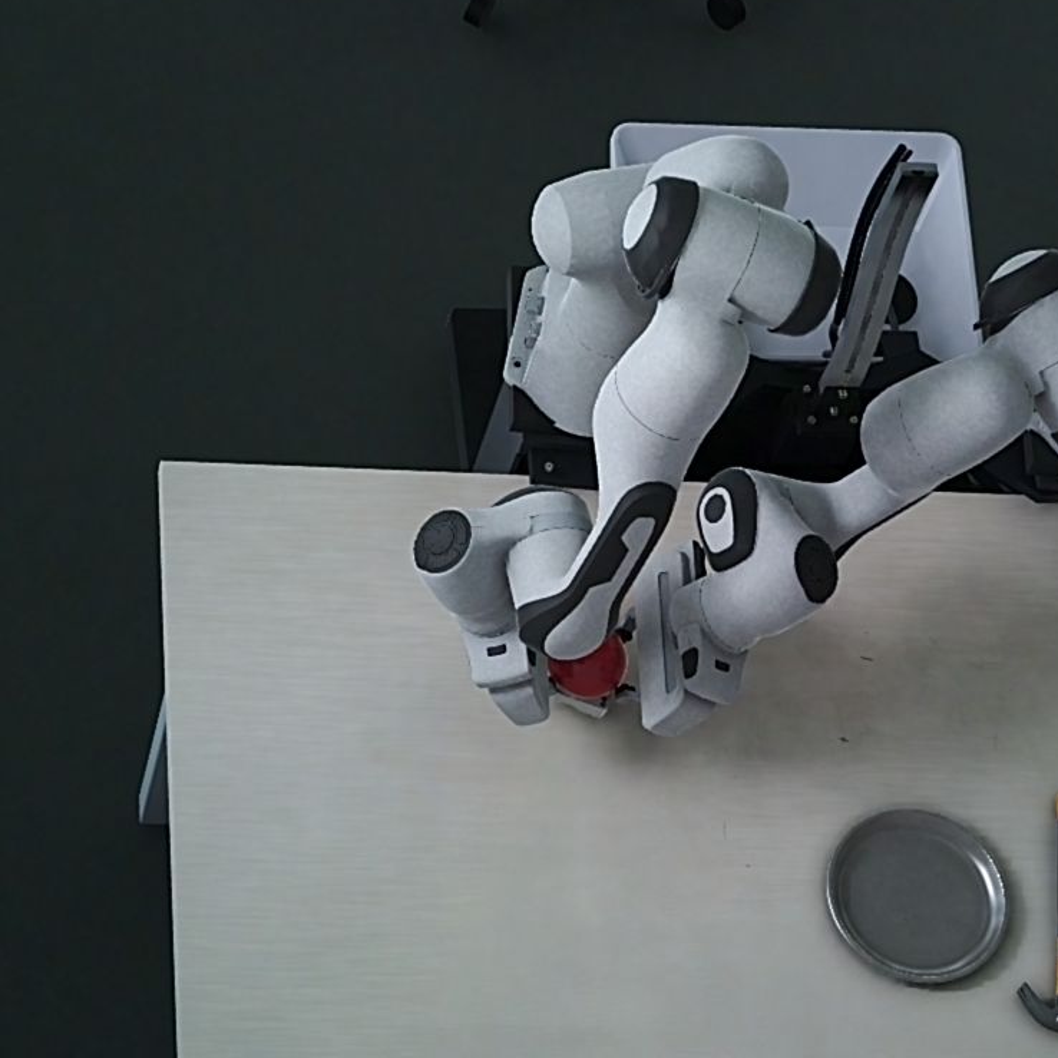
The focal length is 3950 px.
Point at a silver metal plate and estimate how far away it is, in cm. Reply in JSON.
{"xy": [902, 898], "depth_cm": 423.0}
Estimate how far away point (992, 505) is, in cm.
451.2
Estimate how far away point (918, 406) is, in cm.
394.0
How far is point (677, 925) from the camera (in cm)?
415.2
